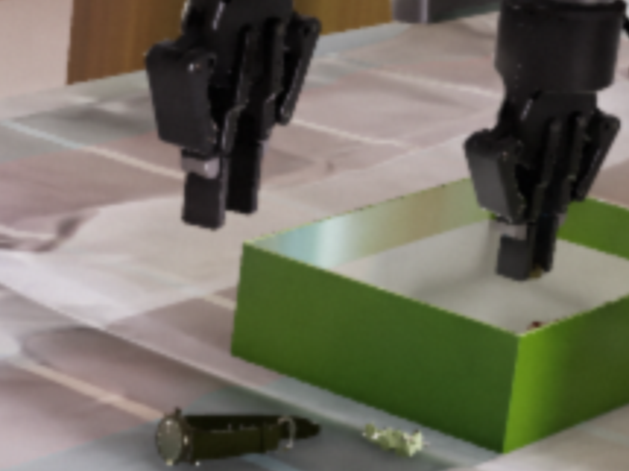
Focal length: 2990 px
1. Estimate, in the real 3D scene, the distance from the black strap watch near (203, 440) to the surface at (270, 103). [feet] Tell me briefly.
About 0.7 ft apart.
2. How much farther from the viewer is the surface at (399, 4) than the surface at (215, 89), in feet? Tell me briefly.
I'd say 1.1 ft.
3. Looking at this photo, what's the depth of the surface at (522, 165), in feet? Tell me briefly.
6.0 ft.
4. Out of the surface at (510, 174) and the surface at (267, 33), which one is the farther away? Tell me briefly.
The surface at (510, 174) is more distant.
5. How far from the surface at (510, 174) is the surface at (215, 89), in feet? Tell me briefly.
The distance is about 1.1 ft.
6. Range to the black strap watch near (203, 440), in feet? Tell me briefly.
Around 5.4 ft.
